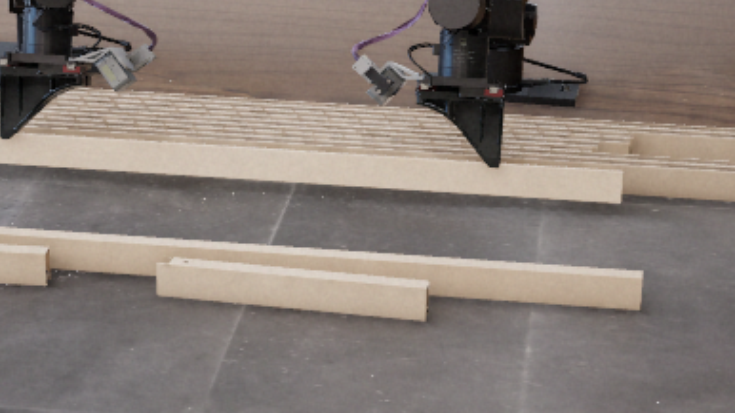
Question: the spot at pixel (149, 168) vs the spot at pixel (80, 322), which is further away
Answer: The spot at pixel (149, 168).

Question: The spot at pixel (149, 168) from the spot at pixel (657, 109), distance?
Answer: 0.69 m.

Question: How far into the scene is the spot at pixel (631, 238), counting from the camera?
Answer: 2.38 m.

Question: How far does the camera sit from the spot at pixel (646, 233)?
Answer: 2.40 m.

Question: I'd like the distance from the camera to the spot at pixel (657, 109).
Answer: 2.74 m.

Question: Estimate depth: the spot at pixel (606, 137).
Answer: 2.59 m.

Question: Distance of the spot at pixel (461, 27) from the lens?
Answer: 2.34 m.

